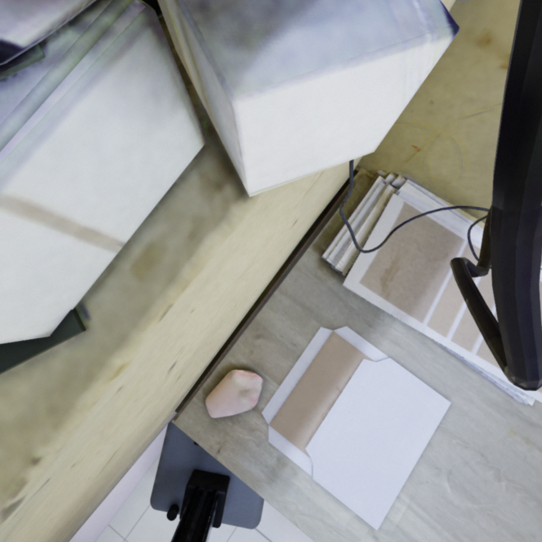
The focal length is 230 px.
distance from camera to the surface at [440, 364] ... 44.8 centimeters
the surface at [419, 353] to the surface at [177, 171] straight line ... 52.7 centimeters
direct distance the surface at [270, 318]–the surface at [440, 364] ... 34.5 centimeters
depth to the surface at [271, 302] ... 46.7 centimeters
